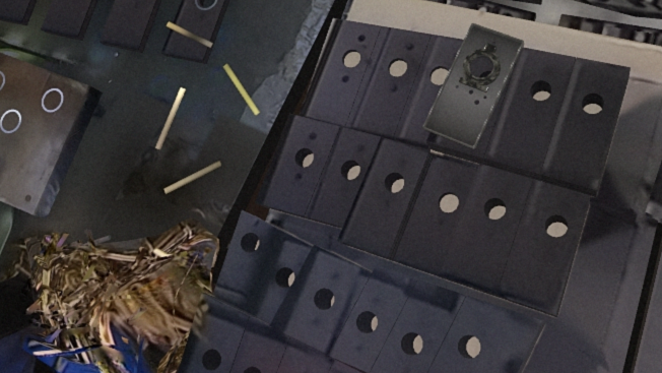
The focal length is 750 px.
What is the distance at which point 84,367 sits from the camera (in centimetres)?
71.1

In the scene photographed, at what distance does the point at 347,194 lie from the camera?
27.55 inches

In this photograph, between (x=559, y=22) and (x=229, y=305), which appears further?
(x=559, y=22)

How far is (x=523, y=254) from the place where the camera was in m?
0.622

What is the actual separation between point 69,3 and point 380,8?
0.351 meters

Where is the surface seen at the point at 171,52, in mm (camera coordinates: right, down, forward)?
(-165, -139, 796)

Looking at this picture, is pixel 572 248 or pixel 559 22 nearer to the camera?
pixel 572 248

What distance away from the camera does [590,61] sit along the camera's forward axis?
64.7 cm

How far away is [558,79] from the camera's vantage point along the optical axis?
652 millimetres

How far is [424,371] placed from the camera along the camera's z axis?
61.7 cm

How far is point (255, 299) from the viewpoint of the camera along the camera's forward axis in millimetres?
696

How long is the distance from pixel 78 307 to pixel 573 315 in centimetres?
44.0

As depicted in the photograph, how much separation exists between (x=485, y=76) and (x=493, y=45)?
0.031 meters

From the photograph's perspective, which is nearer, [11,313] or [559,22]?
[11,313]

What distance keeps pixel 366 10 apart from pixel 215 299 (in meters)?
0.319

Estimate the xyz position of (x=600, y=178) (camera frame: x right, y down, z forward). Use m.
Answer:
(0.231, -0.007, 0.633)

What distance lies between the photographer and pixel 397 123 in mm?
710

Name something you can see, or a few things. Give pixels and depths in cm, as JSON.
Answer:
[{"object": "dark grey rectangular plate", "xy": [483, 247], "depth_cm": 63.4}, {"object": "lock case plate", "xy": [462, 118], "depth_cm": 67.1}]
